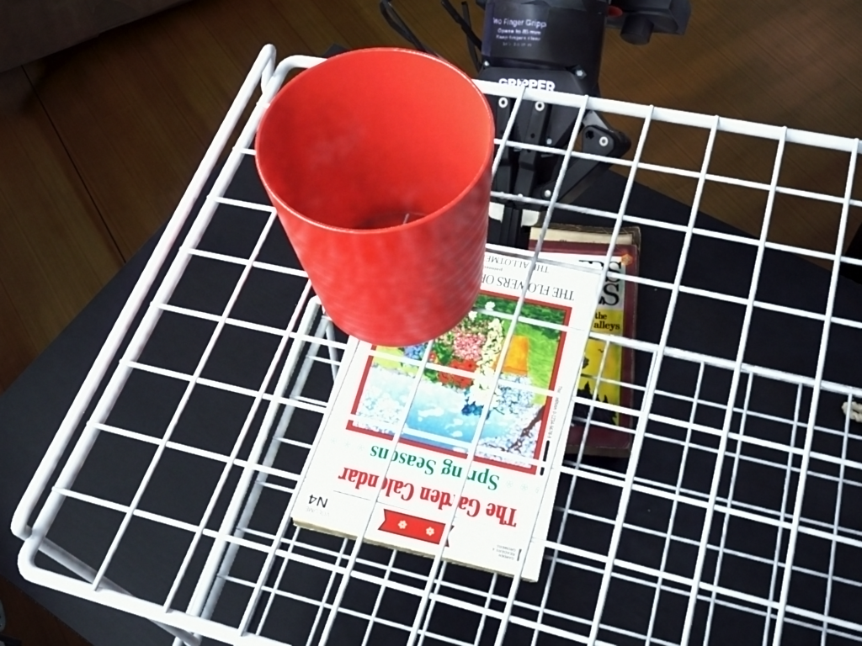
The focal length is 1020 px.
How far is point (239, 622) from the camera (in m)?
0.71
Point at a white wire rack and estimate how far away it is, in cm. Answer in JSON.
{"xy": [274, 590], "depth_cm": 53.0}
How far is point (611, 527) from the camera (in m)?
0.73
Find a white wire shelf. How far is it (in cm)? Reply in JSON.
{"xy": [161, 616], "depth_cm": 33.6}
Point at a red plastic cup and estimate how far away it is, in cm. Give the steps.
Position in the image: (394, 157)
Endpoints: (334, 56), (460, 321)
Apparent size = √((460 - 334)² + (321 - 56)²) = 293 px
Real size ≈ 10.2 cm
Depth = focal length · real size / apparent size = 1020 · 10.2 / 293 = 35.5 cm
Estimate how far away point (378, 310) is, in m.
0.35
